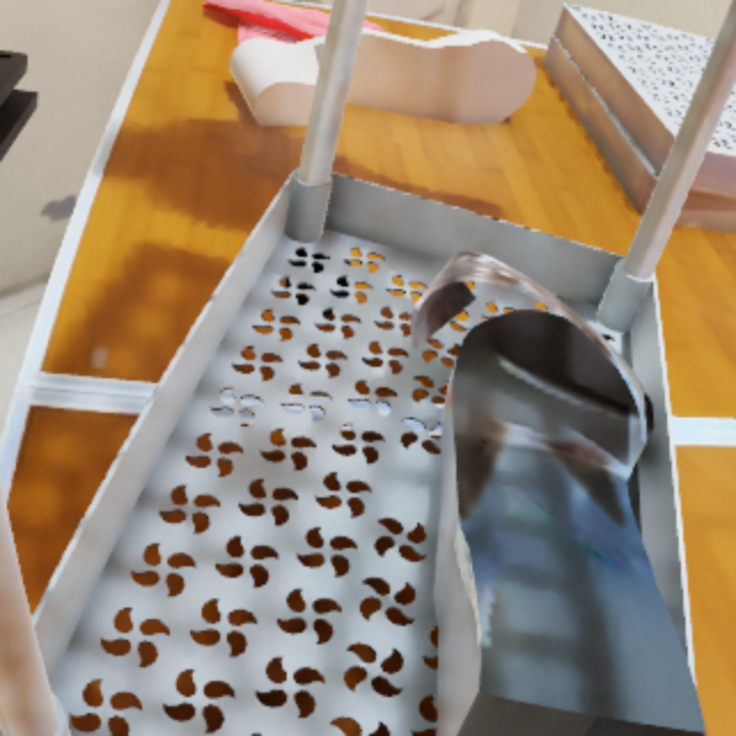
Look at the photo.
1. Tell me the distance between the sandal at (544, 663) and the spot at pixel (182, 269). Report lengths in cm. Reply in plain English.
It comes to 33.4 cm.
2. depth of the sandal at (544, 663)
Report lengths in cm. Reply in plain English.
About 21.7 cm.
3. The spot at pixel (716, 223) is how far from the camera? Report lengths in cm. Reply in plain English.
That's 64.9 cm.
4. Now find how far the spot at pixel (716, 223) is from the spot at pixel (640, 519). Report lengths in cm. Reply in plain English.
That's roughly 39.0 cm.
